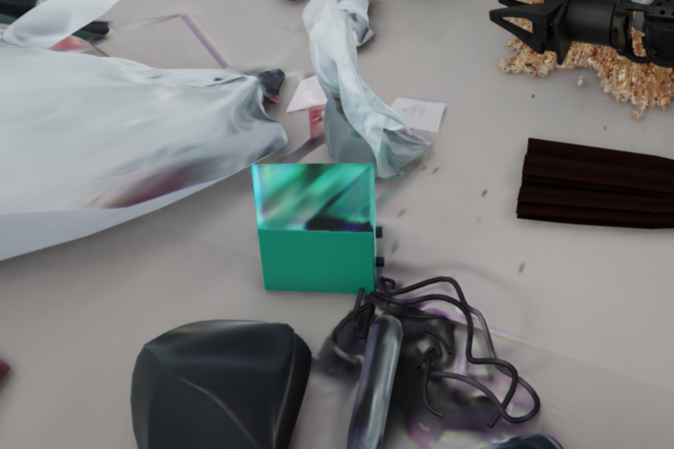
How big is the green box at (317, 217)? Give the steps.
Real size ≈ 14.1 cm
Edge pixels: (317, 163), (318, 292)
Apparent size = √((318 - 317)² + (292 - 163)²) = 129 px
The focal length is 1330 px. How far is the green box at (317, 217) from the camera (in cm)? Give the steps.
Distance from the camera = focal length · real size / apparent size = 1330 · 14.1 / 129 = 145.4 cm
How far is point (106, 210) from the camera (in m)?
1.46
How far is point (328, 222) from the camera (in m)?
1.41
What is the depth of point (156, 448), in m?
1.24
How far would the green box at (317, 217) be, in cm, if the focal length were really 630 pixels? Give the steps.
Distance from the camera = focal length · real size / apparent size = 630 · 14.1 / 129 = 68.9 cm
